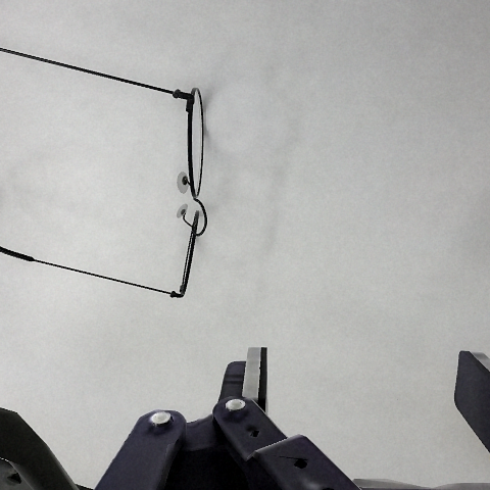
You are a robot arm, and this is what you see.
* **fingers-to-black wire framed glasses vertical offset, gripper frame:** Up 0.098 metres.
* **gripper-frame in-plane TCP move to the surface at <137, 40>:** Left 0.093 metres, then up 0.127 metres.
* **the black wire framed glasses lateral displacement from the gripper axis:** Left 0.065 metres.
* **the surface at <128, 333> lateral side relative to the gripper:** Left.
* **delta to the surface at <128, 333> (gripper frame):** Left 0.148 metres, then down 0.063 metres, then forward 0.174 metres.
